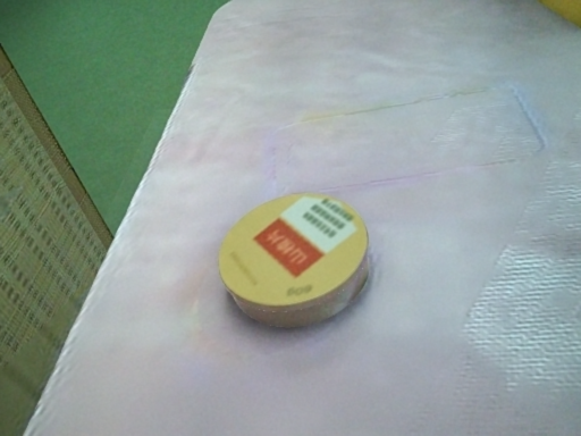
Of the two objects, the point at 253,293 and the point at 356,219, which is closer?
the point at 253,293

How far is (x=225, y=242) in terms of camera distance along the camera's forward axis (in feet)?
0.92

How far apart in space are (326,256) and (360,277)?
21mm

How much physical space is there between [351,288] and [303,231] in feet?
0.14

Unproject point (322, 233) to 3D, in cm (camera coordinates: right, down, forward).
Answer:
(1.7, 0.8, 27.1)

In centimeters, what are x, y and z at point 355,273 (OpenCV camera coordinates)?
(3.2, 2.7, 25.0)

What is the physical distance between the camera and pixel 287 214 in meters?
0.29

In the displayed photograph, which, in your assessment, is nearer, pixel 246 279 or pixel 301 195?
pixel 246 279

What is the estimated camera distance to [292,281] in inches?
9.92

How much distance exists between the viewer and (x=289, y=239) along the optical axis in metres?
0.27

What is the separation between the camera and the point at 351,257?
10.06 inches

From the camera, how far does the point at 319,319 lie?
25.6 centimetres

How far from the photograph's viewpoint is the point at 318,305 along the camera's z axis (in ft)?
0.82

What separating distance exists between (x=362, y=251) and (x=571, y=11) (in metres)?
0.31

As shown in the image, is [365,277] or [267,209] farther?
[267,209]

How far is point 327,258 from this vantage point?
0.26 m

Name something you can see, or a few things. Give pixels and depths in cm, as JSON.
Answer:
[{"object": "round yellow tin", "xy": [300, 261], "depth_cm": 26.0}]

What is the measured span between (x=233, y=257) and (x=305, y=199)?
0.06 m
